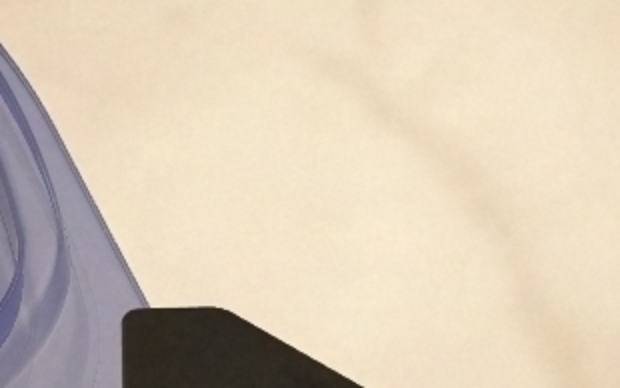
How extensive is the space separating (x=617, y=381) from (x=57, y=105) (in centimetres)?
10.1

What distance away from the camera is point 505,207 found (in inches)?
25.15

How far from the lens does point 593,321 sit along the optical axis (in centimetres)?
62.1

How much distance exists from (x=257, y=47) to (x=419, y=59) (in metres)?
0.025

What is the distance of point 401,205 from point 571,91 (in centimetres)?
3.4

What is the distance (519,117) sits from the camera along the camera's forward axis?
65.2 centimetres

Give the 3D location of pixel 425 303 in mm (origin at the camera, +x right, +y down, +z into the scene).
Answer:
(16, 15, 626)

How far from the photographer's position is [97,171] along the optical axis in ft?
2.131

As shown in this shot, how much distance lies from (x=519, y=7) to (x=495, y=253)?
2.08 inches

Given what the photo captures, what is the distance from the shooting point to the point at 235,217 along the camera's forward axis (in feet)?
2.102

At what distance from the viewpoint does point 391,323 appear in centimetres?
62.3

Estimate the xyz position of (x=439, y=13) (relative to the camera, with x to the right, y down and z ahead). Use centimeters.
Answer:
(1.9, -2.7, 67.0)

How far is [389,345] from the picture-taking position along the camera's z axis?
0.620 m

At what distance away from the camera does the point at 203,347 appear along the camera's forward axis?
51.3cm

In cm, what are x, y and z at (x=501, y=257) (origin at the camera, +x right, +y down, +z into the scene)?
(2.7, 0.9, 63.2)

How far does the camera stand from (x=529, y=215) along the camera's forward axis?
0.637 metres

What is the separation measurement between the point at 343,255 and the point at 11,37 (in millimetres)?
71

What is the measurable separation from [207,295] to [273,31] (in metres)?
0.056
